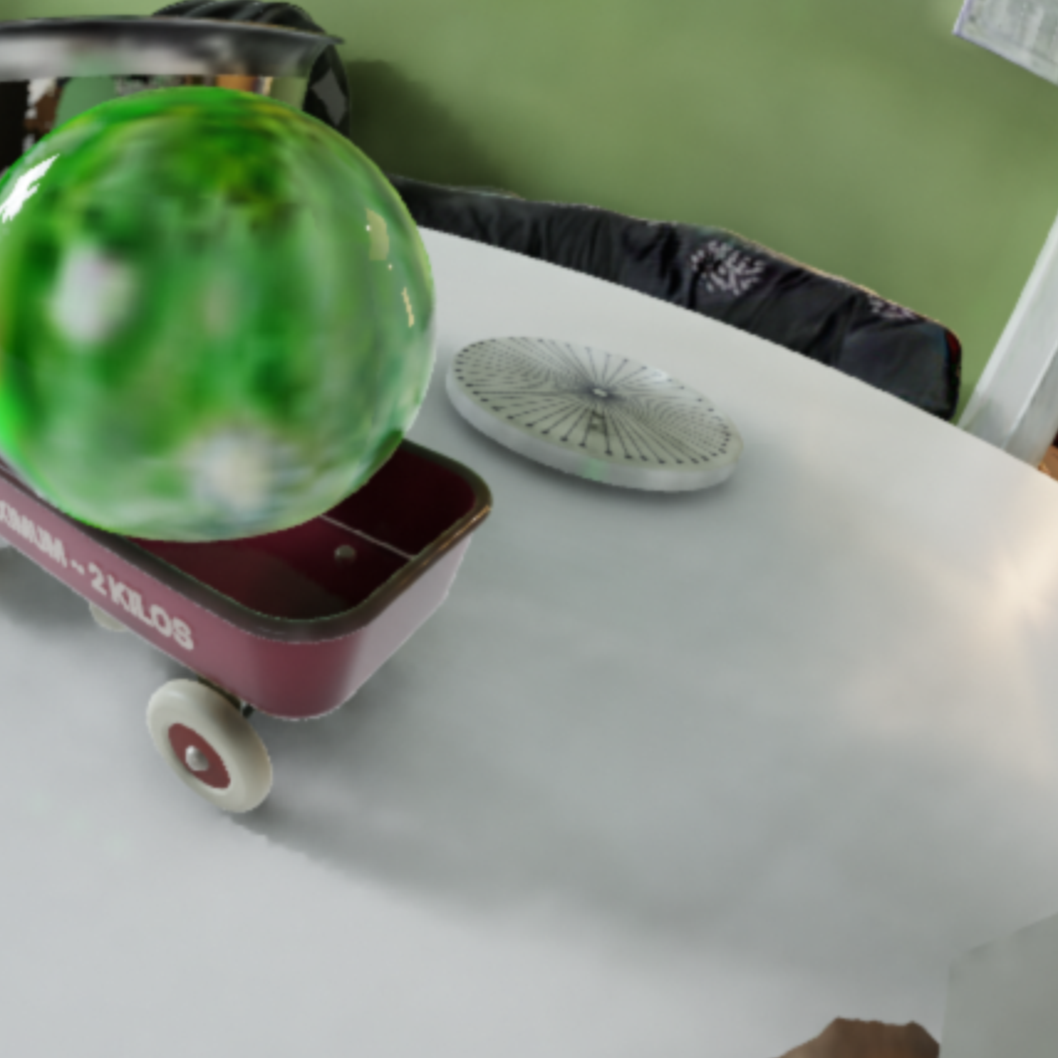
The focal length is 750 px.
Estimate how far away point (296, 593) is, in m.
0.104
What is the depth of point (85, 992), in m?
0.073
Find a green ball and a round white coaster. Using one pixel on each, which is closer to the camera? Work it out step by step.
Green ball: at (189, 251), depth: about 5.5 cm
Round white coaster: at (672, 447), depth: about 22.5 cm
Depths: 5.5 < 22.5
Answer: green ball
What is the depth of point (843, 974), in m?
0.109
